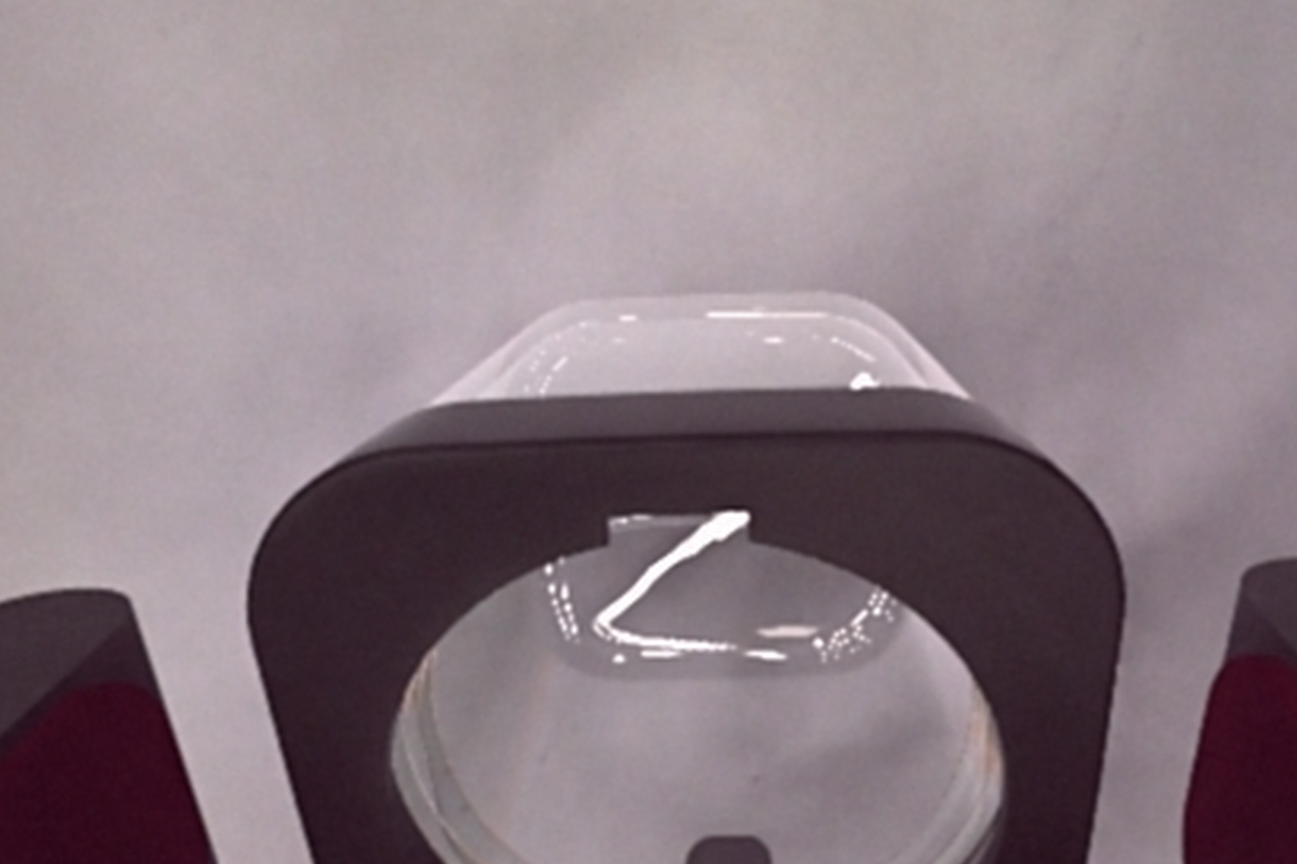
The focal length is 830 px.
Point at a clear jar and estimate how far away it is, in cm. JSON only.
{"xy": [741, 713], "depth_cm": 14.5}
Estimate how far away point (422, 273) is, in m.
0.14
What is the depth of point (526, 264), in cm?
13.6
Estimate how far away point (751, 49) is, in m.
0.12
